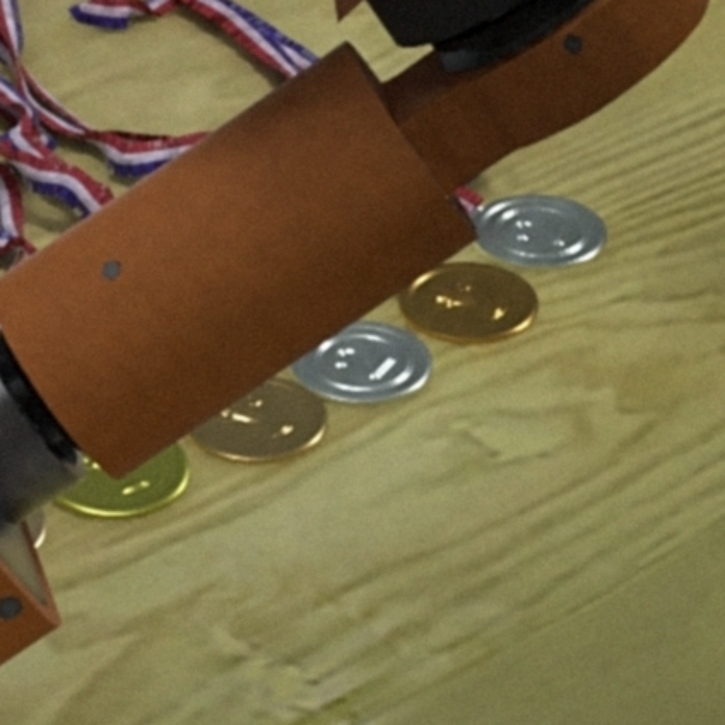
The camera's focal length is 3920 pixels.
1. Give me the direct distance from the striped medal ribbon at (132, 153) to the silver medal at (532, 241). I need it in meters.
0.116 meters
2. Give me the direct distance from the gold medal at (447, 310) to the surface at (642, 0). I need it in meters.
0.361 meters
3. Give me the direct distance from the surface at (353, 524) to the surface at (93, 218). I need it in meters.
0.269 meters
